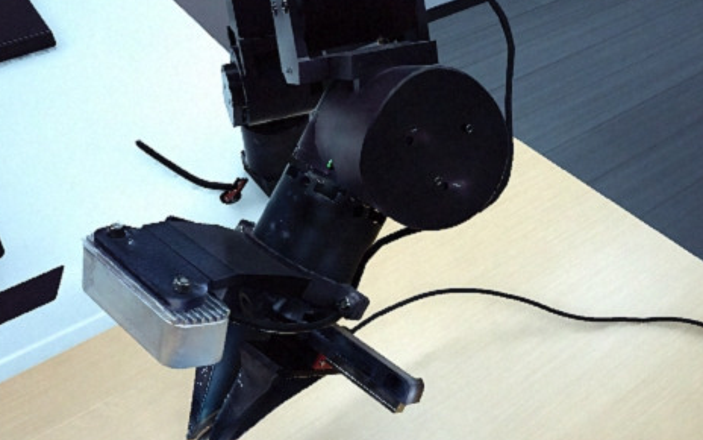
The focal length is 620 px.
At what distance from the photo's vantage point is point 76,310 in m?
0.480

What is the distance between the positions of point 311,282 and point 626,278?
0.301 m

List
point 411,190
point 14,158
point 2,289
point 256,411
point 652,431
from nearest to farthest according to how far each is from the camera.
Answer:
point 411,190 → point 256,411 → point 652,431 → point 2,289 → point 14,158

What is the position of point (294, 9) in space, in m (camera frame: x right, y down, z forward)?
(-0.024, -0.090, 0.270)

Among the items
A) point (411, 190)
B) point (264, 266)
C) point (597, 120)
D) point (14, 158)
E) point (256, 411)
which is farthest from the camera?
point (597, 120)

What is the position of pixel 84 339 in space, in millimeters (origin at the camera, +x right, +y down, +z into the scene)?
(-202, 90, 468)

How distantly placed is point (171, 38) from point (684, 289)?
24.80 inches

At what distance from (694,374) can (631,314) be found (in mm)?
58

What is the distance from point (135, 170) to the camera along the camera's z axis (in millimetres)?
597

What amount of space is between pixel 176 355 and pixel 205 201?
0.353 m

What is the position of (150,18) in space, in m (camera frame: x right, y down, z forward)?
(-0.258, -0.257, 0.810)

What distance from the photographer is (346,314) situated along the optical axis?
0.950 ft

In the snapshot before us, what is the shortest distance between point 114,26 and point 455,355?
62.4cm

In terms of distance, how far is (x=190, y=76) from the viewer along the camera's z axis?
0.712 meters

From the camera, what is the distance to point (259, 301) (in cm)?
29.5

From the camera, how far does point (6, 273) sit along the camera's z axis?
508 mm

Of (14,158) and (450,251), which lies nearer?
(450,251)

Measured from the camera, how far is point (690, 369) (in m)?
0.413

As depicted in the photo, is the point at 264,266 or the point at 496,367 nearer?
the point at 264,266

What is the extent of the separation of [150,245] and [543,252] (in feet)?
1.127

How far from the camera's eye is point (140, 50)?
2.475ft

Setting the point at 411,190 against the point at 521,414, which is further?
the point at 521,414

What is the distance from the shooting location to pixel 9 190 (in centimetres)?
58.0
